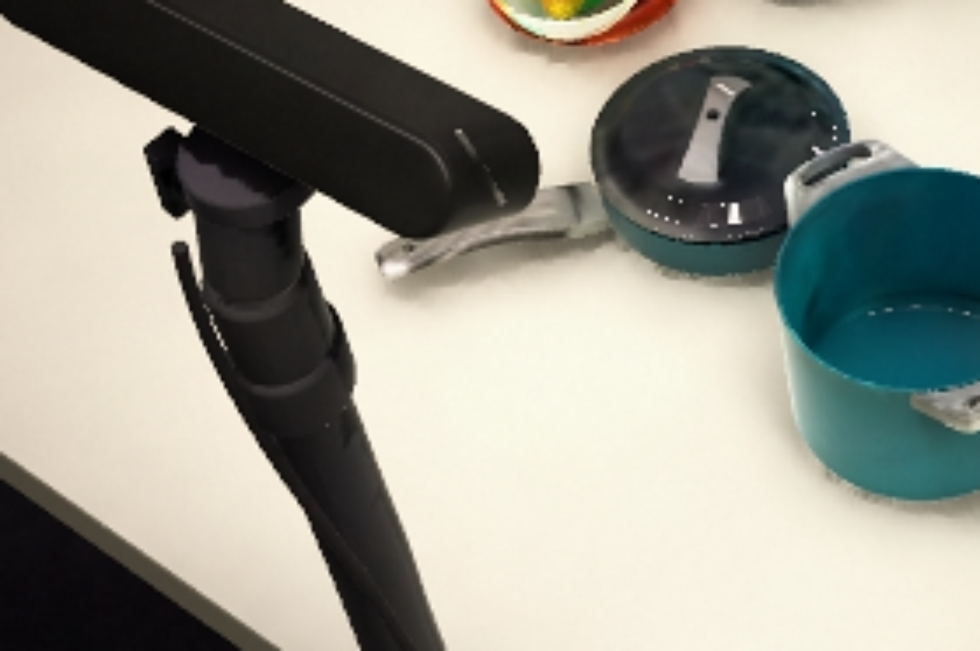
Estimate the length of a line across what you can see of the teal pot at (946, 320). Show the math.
Real size ≈ 13.4 cm
Edge pixels: (918, 164), (918, 499)
Size in pixels = 499 − 164 = 335 px
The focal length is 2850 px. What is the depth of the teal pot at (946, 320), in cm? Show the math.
Distance = focal length × real size ÷ size in pixels = 2850 × 13.4 ÷ 335 = 114.0 cm
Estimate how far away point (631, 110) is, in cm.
123.8
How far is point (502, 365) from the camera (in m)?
1.200
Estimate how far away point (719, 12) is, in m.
1.326
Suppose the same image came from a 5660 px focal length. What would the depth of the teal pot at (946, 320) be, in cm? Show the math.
Distance = focal length × real size ÷ size in pixels = 5660 × 13.4 ÷ 335 = 226.4 cm
